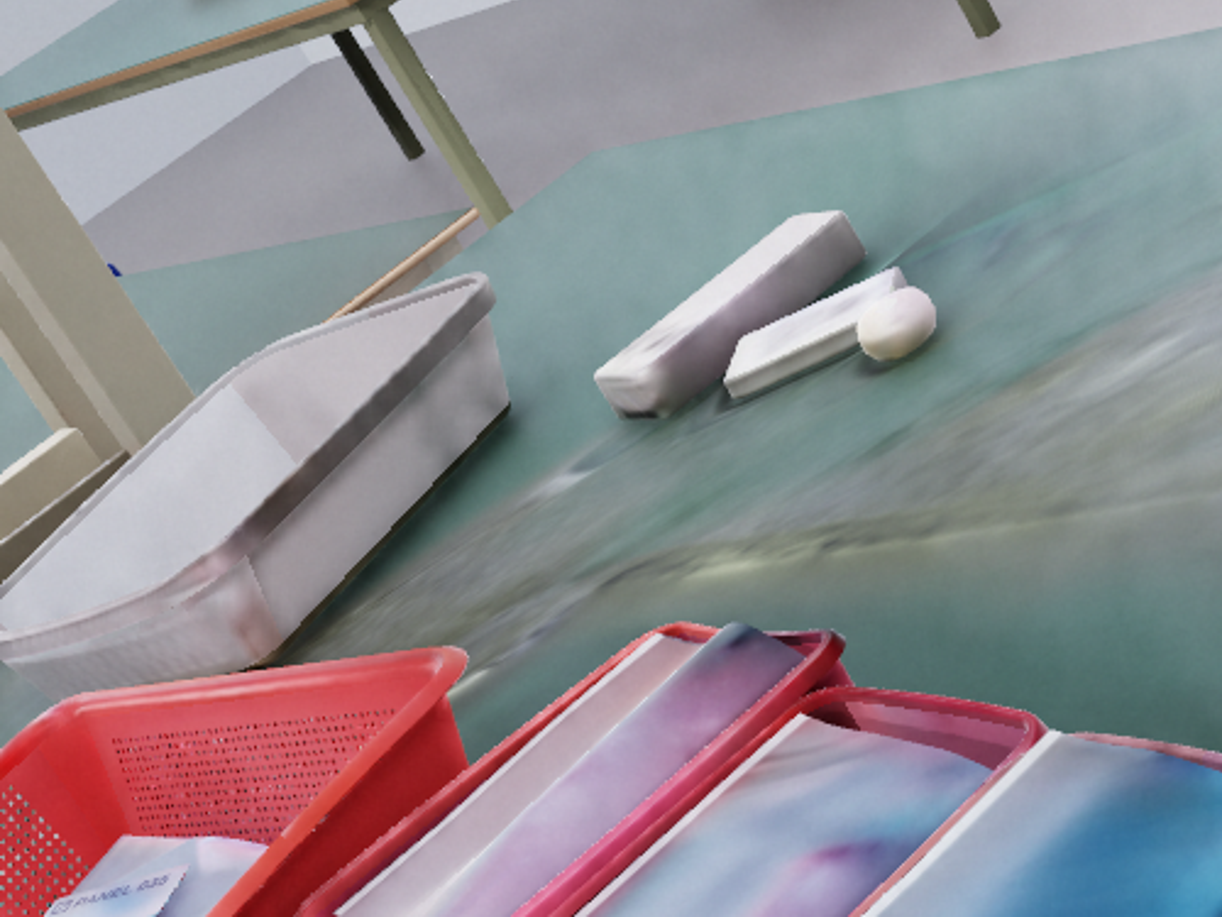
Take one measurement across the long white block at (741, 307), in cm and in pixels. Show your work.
Real span ≈ 18.6 cm
Edge pixels: (613, 410), (850, 220)
Span in the image = √((850 − 613)² + (410 − 220)²) = 304 px
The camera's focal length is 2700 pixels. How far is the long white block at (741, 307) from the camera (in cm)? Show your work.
Distance = focal length × real span ÷ span in the image = 2700 × 18.6 ÷ 304 = 165.2 cm
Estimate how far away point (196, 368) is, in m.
2.395
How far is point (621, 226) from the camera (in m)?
2.036
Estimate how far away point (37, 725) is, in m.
1.362
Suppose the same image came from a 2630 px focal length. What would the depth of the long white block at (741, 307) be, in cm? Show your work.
Distance = focal length × real span ÷ span in the image = 2630 × 18.6 ÷ 304 = 160.9 cm
